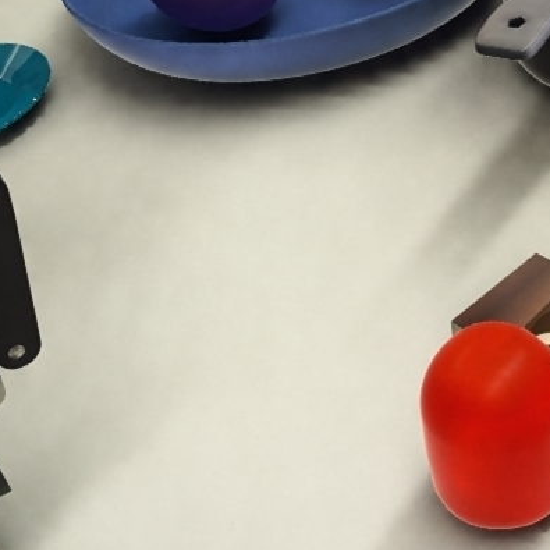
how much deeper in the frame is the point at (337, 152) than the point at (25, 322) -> 0.190m
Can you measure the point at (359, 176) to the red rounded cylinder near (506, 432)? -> 0.201m
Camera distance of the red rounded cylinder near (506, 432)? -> 0.288m
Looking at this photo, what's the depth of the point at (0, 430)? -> 0.401m
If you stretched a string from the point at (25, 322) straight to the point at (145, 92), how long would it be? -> 0.281m
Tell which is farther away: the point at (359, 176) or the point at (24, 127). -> the point at (24, 127)
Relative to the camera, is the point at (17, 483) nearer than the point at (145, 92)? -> yes
